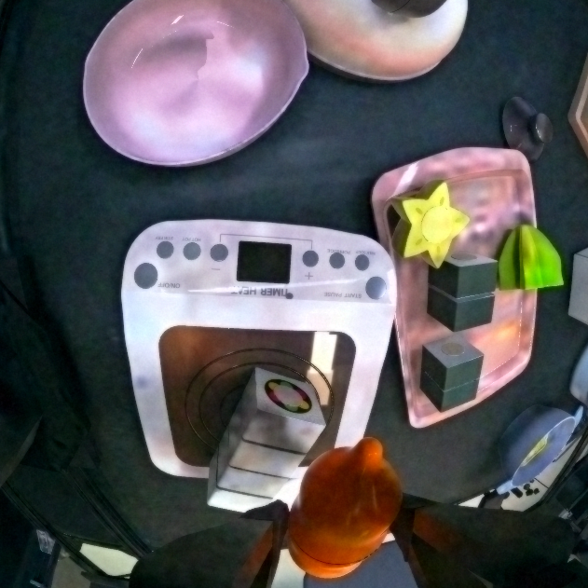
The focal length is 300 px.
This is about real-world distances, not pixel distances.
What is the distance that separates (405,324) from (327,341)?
76 millimetres

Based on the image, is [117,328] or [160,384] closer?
[160,384]

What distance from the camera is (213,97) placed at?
0.144m

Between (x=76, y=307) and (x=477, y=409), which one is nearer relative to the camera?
(x=76, y=307)

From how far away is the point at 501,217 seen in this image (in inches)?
7.63

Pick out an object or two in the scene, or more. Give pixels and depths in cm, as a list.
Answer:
- blue pot (527, 428): 25.5 cm
- orange toy (313, 563): 7.7 cm
- white block (229, 475): 14.3 cm
- toy frying pan (218, 47): 13.4 cm

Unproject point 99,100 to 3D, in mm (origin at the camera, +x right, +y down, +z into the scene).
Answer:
(-108, -105, 117)

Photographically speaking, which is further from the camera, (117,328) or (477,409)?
(477,409)

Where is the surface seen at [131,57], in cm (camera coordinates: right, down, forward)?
(-9.9, -14.1, 12.3)

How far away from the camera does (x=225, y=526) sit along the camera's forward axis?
0.068 m

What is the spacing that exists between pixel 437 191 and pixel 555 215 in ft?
0.588

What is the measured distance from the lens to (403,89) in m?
0.159

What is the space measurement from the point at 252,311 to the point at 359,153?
0.115 meters

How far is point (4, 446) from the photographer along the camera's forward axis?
0.115 meters

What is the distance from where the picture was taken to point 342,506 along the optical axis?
7.2 cm

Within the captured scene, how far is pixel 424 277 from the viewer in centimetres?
20.0

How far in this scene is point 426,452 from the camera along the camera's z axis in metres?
0.270

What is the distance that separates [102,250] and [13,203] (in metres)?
0.089
